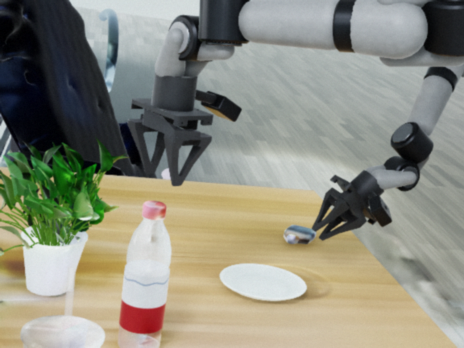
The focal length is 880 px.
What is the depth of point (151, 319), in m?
1.22
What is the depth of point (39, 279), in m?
1.35
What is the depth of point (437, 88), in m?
1.68
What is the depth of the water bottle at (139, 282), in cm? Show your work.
True span ≈ 6.2 cm
Edges: (123, 280), (168, 286)
Span in the image = √((168 - 123)² + (286 - 280)²) = 45 px
Depth = focal length · true span / span in the image = 880 · 6.2 / 45 = 121.2 cm
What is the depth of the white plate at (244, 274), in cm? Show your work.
True span ≈ 15.2 cm
Edges: (220, 275), (306, 289)
Span in the image = √((306 - 220)² + (289 - 275)²) = 87 px
Depth = focal length · true span / span in the image = 880 · 15.2 / 87 = 153.7 cm
